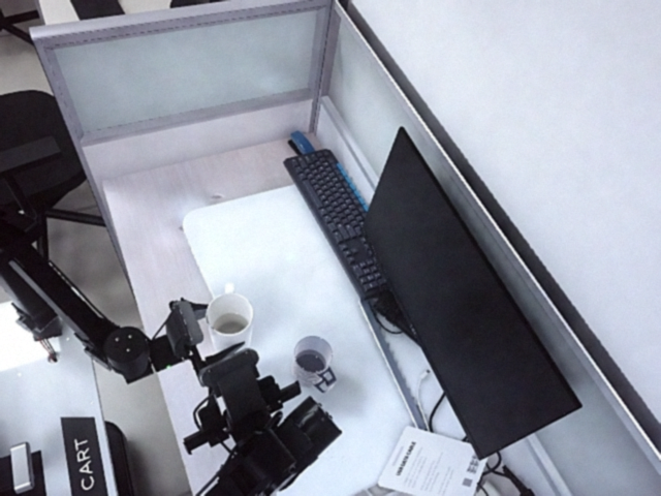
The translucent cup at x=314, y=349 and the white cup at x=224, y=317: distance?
21.0 cm.
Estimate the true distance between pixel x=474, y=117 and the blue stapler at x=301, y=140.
64.9 cm.
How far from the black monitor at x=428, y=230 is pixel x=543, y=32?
36.3 cm.
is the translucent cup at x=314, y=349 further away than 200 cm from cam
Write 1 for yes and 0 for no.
0
